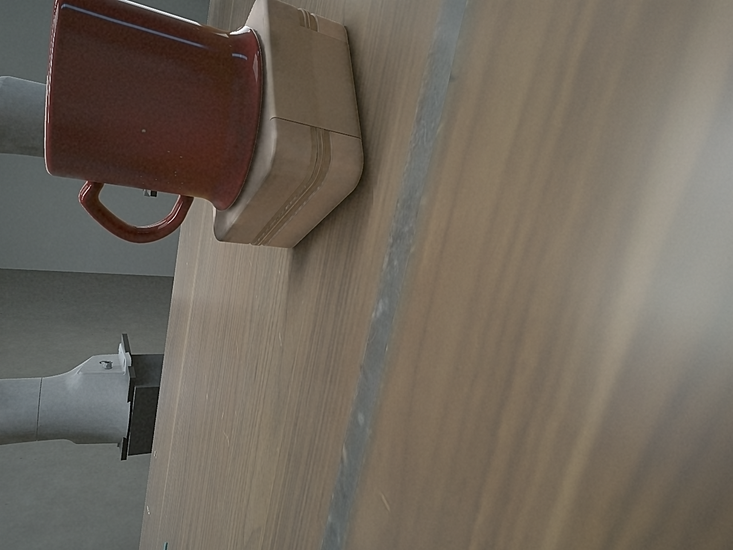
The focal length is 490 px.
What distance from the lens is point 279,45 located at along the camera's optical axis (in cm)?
22.4

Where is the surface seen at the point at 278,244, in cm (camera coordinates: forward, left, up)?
(28.6, 5.1, 1.8)

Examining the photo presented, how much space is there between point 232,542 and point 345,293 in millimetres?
240

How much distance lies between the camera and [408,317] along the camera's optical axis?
0.194 metres

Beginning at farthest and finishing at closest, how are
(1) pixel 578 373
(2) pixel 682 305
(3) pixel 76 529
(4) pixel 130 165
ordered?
(3) pixel 76 529 > (4) pixel 130 165 > (1) pixel 578 373 > (2) pixel 682 305

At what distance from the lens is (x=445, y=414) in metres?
0.171

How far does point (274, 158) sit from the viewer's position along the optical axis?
8.19 inches

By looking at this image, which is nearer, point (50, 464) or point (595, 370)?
point (595, 370)

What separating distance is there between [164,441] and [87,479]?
40.68 inches

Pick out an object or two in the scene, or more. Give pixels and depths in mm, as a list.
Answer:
- red cup (149,114): 201 mm

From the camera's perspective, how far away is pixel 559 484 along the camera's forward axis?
0.131 meters

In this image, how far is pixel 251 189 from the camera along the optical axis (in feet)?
0.746

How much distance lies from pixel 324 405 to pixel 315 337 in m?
0.036

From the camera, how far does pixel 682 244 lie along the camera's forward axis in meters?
0.109

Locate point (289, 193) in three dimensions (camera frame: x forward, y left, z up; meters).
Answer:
(0.231, 0.036, 0.038)

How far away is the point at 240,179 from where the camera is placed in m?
0.228

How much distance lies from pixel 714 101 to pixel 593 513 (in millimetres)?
100

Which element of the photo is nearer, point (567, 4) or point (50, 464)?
point (567, 4)
